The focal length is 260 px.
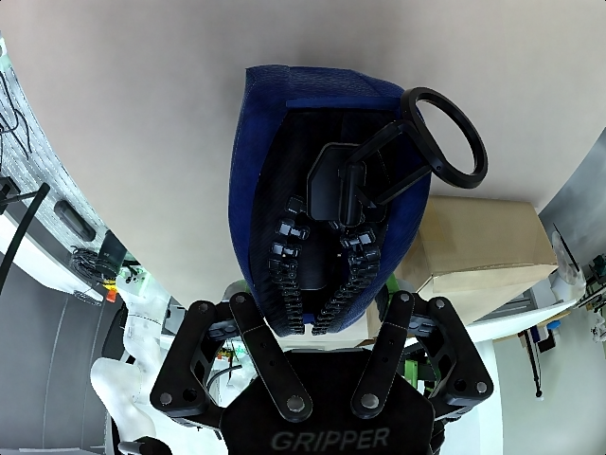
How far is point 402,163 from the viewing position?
0.075 m

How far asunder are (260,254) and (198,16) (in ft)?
0.486

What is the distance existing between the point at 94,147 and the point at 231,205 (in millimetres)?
219

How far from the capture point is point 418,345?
0.275m

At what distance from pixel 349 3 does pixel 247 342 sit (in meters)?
0.182

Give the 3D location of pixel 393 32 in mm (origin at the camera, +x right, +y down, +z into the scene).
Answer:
(56, -119, 122)

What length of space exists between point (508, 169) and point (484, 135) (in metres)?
0.064

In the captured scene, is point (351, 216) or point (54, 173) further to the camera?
point (54, 173)

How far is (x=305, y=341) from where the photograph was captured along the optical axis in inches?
65.55

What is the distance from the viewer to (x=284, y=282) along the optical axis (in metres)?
0.100

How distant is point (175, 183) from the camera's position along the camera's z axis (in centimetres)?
23.2

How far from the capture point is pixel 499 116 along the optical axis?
158mm

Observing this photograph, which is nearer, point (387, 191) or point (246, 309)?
point (387, 191)

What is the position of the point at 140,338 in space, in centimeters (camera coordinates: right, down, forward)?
(-43.7, 29.9, 56.1)

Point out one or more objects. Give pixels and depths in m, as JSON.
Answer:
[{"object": "dark blue bag", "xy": [321, 124], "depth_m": 0.073}, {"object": "black elongated box", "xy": [85, 230], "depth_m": 0.513}]

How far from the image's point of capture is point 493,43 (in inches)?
4.40

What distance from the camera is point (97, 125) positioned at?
6.61 inches

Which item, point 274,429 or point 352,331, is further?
point 352,331
